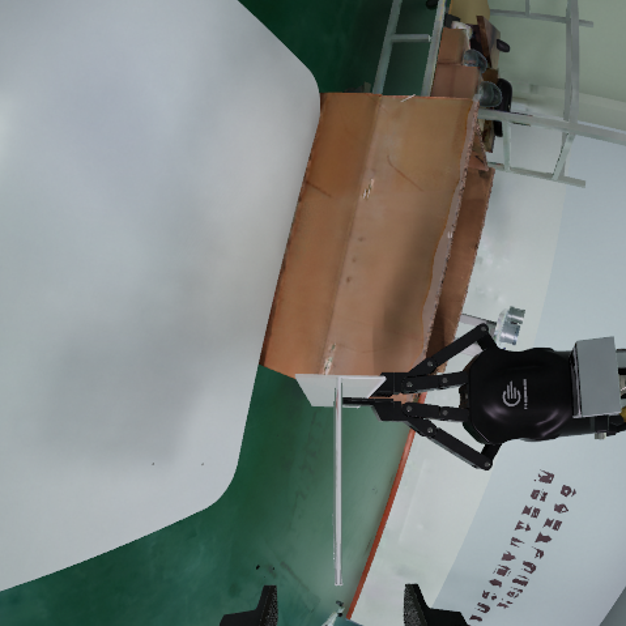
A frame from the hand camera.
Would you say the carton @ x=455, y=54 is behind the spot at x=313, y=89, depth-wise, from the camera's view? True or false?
true
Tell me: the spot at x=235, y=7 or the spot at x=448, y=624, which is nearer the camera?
the spot at x=448, y=624
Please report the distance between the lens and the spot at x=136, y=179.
0.320 metres
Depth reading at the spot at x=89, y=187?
0.284 metres
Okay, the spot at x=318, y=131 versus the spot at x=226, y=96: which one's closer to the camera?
the spot at x=226, y=96
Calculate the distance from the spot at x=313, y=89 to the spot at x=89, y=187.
0.331 metres
